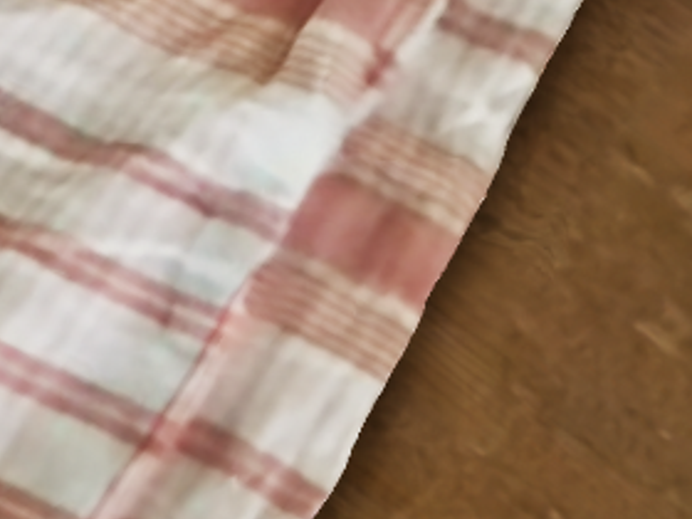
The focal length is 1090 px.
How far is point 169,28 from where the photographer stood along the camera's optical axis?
27.8 centimetres

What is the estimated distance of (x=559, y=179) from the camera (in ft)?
0.920

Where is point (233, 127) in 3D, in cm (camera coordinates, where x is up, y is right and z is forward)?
(3.1, -2.7, 26.3)

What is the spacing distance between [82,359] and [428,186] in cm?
9.3

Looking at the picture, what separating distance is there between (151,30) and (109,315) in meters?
0.074

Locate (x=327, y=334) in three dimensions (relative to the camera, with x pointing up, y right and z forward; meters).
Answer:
(-0.018, -0.004, 0.258)

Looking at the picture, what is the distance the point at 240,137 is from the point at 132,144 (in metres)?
0.026

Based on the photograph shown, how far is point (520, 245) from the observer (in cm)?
27.4

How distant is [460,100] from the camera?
0.277m

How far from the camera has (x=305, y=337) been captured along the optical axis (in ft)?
0.843

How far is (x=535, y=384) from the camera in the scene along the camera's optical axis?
264 millimetres

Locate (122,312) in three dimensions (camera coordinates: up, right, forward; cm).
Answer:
(-1.2, -5.2, 25.3)

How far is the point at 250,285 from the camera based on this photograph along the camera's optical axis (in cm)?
25.0

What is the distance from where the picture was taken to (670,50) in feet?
0.962

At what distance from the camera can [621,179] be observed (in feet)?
0.924
